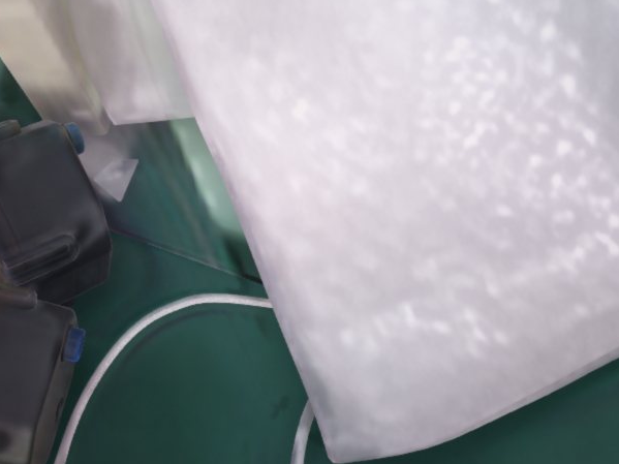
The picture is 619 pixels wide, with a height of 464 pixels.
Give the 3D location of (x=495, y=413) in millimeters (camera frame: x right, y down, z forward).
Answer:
(63, 62, 314)

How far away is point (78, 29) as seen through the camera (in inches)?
14.96

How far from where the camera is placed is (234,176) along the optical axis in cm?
32.9

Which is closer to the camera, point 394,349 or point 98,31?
point 394,349

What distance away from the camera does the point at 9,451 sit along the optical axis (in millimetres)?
325

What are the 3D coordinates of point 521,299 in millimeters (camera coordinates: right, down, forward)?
(76, 24, 330)

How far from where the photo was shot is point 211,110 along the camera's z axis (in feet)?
1.093

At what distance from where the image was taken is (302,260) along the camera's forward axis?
0.325 meters

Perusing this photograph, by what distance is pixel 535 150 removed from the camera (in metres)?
0.341

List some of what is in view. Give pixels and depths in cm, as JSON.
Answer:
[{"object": "valve", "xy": [13, 408], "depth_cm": 32.4}]

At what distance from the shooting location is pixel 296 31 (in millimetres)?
347

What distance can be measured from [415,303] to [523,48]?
103 millimetres

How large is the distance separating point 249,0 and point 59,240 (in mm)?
116

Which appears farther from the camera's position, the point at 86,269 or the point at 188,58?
the point at 86,269

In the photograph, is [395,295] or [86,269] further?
[86,269]

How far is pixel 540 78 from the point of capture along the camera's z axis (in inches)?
13.44

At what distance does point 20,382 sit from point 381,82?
172 millimetres

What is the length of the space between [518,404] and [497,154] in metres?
0.091
